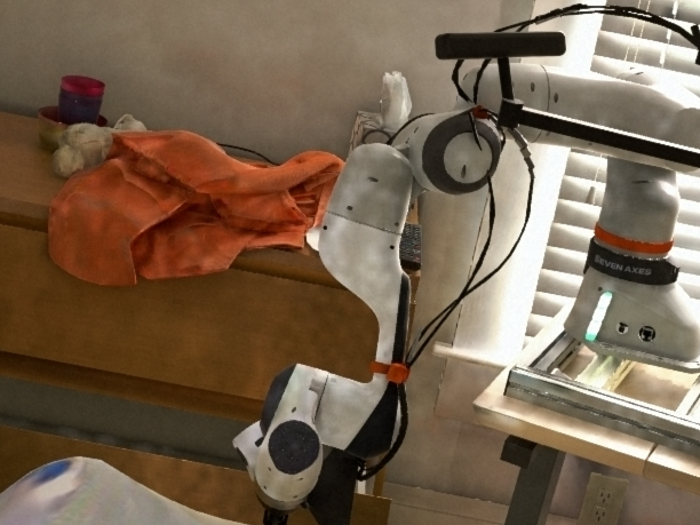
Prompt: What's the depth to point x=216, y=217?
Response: around 319 cm

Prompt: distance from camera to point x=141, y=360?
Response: around 324 cm

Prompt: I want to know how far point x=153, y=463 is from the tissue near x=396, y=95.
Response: around 81 cm

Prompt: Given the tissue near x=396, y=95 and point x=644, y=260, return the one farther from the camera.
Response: the tissue near x=396, y=95

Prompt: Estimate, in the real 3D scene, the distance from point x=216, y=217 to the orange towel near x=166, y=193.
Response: around 9 cm

